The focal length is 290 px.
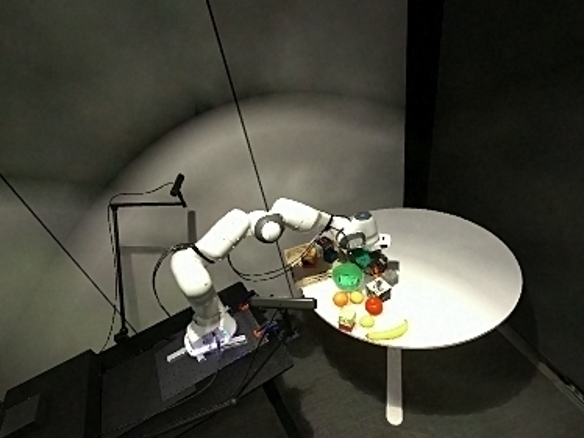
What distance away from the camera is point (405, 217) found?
1806 mm

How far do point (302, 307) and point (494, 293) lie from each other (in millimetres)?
966

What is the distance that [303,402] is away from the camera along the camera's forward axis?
5.429 ft

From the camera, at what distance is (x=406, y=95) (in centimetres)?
186.2

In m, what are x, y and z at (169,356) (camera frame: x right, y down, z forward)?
(-0.523, 0.590, 1.143)

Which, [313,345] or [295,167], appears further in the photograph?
[313,345]

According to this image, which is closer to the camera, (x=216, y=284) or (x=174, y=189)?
(x=174, y=189)

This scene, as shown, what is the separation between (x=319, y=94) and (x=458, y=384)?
1.797 m

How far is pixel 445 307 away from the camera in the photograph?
1.212 metres

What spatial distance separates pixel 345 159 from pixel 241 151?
0.667 meters

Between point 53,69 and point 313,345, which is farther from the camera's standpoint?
point 313,345

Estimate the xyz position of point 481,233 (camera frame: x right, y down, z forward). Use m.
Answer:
(0.962, 0.091, 1.562)

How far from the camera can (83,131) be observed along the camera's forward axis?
4.717ft

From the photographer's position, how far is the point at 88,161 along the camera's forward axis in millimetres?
1497

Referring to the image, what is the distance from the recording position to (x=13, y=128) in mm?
1347

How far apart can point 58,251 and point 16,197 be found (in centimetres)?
36.5

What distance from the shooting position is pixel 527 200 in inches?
57.22
